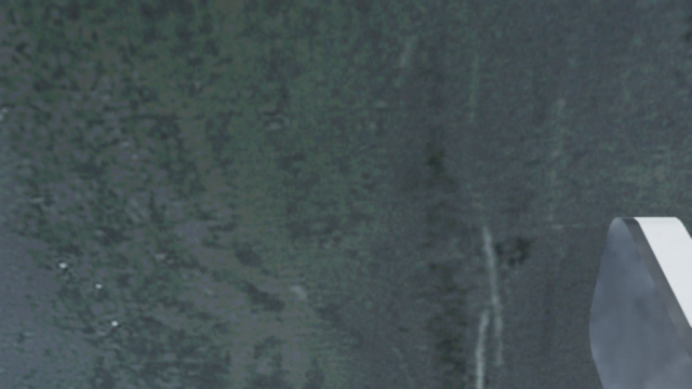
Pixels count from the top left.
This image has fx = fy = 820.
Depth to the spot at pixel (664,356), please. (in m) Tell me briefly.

Roughly 0.083 m from the viewpoint.

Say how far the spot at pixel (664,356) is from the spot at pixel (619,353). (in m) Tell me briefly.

Estimated: 0.014 m.

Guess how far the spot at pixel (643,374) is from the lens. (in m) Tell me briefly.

The spot at pixel (643,374) sits about 0.089 m away.

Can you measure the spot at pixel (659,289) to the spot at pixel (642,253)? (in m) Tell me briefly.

Roughly 0.006 m.

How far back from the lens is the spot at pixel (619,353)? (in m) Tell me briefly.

Looks like 0.097 m.

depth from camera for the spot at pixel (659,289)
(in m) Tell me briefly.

0.085 m.

